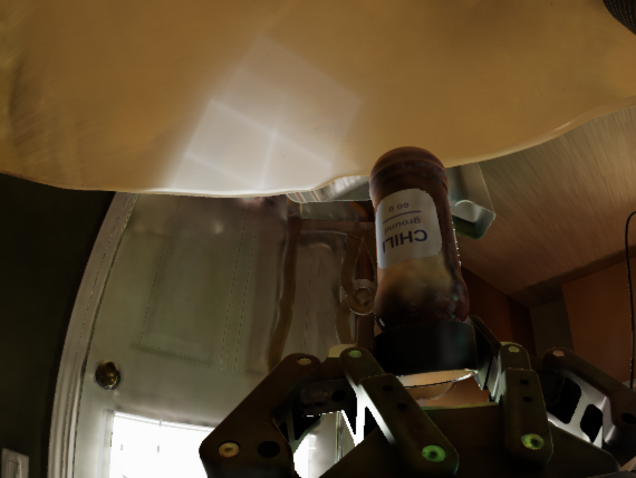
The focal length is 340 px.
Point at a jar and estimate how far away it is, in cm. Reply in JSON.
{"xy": [416, 220], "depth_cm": 15.2}
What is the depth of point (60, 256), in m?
0.66
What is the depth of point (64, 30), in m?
0.14
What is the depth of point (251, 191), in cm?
33.0
